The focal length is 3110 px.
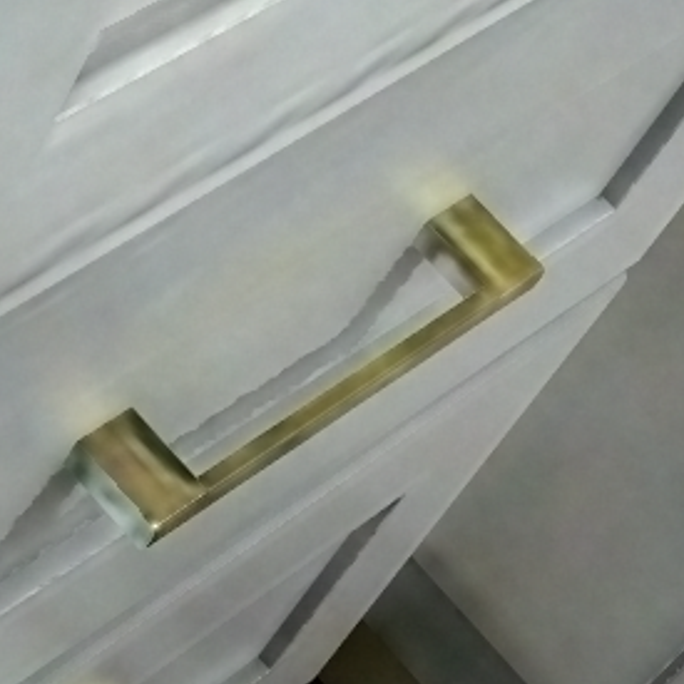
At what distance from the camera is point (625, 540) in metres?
1.209

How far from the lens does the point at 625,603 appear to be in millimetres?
1223

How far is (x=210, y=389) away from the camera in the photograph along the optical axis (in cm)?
77.0

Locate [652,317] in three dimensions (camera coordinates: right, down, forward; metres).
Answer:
(0.114, -0.009, 1.150)

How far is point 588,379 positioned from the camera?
3.887ft

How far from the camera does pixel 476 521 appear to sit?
49.57 inches

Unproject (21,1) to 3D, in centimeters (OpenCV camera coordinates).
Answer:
(-4.6, -4.9, 44.6)

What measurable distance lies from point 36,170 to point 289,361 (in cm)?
30.6

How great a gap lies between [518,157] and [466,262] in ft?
0.129

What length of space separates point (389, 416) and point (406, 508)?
0.510ft

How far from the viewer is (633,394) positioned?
3.848ft

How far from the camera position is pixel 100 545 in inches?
30.93

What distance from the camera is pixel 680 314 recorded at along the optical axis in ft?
3.743

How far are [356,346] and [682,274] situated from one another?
0.302 meters

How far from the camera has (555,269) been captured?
94.1 centimetres

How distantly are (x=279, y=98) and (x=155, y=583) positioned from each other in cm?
31.2

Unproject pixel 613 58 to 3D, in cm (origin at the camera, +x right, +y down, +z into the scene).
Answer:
(6.7, -7.0, 77.8)
